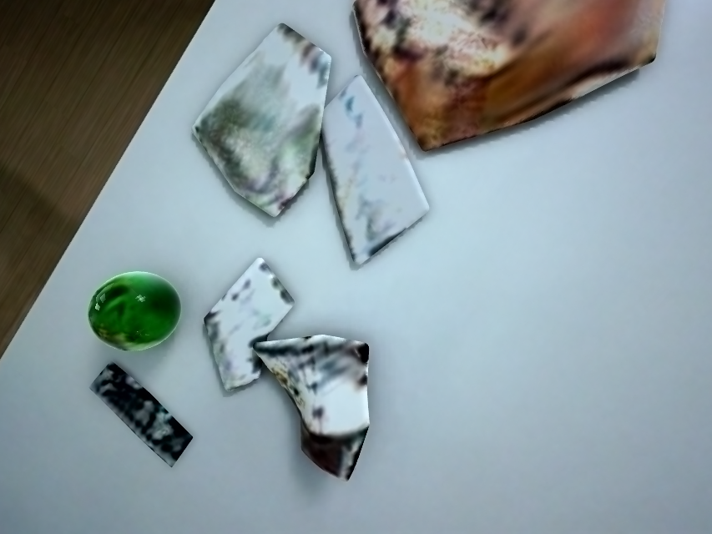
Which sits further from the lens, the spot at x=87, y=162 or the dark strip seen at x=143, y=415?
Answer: That would be the spot at x=87, y=162.
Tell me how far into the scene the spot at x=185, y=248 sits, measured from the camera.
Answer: The spot at x=185, y=248 sits about 274 millimeters away.
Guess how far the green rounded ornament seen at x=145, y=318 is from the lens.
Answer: The camera is 225 millimeters from the green rounded ornament seen at x=145, y=318.
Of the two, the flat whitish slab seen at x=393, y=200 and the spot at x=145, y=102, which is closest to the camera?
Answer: Going with the flat whitish slab seen at x=393, y=200.
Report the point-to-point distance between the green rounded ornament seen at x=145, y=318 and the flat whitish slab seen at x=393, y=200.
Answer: The distance is about 210 millimeters.
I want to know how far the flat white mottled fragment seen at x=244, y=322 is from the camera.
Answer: It's about 261 millimeters away.
